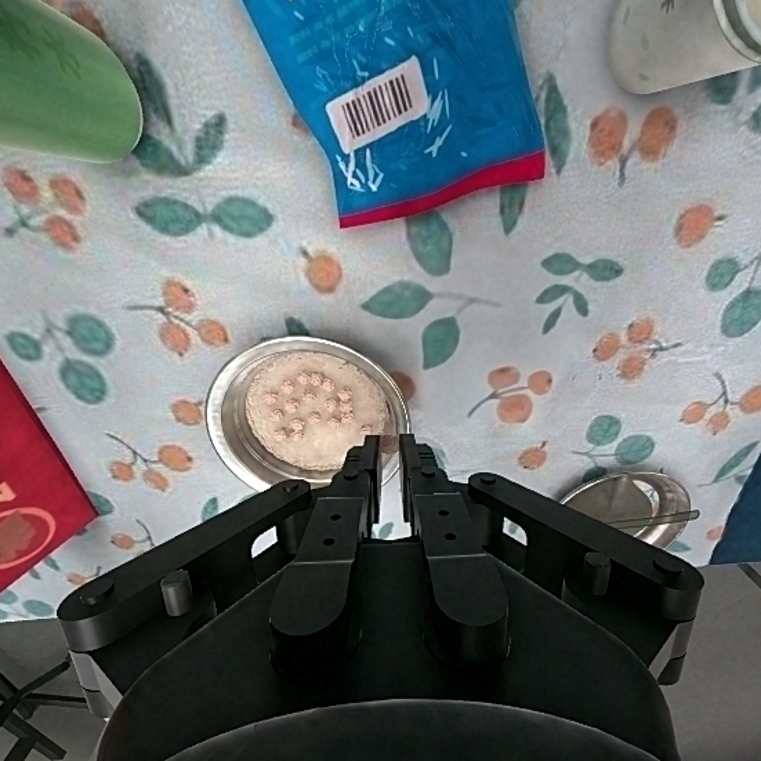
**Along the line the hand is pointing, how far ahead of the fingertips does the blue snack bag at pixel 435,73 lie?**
5.4 cm.

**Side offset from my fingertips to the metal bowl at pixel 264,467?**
9.4 cm to the left.

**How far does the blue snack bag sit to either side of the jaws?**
2.3 cm to the right.

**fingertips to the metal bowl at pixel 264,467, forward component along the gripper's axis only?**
10.3 cm.

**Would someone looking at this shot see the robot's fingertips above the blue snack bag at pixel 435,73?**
No.

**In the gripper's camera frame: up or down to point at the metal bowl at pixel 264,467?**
Down.

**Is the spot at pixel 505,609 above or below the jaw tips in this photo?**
Below.

